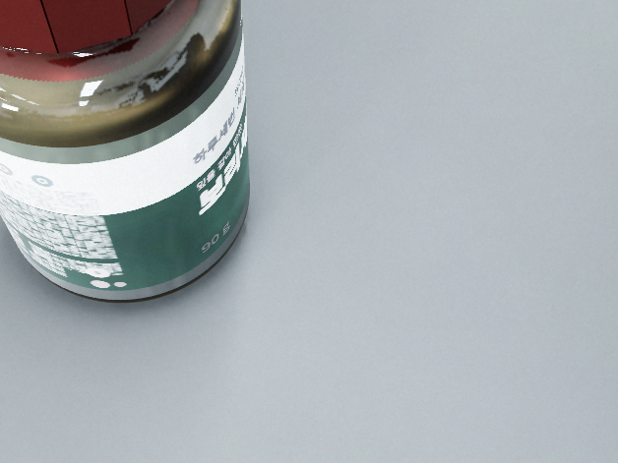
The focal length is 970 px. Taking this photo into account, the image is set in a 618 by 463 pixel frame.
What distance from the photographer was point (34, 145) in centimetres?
17.5

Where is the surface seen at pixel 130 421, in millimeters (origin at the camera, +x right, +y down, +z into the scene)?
(-43, 46, 236)

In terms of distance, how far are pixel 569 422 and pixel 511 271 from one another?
42 mm

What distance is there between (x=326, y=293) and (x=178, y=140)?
0.261 feet

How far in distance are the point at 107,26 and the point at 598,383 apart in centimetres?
15.4

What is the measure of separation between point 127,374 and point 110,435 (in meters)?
0.016

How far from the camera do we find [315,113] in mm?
276

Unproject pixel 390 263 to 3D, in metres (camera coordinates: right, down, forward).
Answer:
(0.022, 0.009, 0.256)

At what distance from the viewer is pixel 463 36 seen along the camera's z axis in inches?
11.41

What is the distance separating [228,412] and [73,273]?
5.0 centimetres

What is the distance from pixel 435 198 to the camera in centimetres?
26.5

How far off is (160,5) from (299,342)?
107 mm

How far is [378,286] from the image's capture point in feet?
0.831

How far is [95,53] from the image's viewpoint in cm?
16.8

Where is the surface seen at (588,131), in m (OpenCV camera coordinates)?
(0.081, -0.029, 0.277)

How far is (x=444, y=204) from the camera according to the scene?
26.5cm

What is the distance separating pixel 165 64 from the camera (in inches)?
6.72

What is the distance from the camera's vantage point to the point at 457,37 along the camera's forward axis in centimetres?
29.0
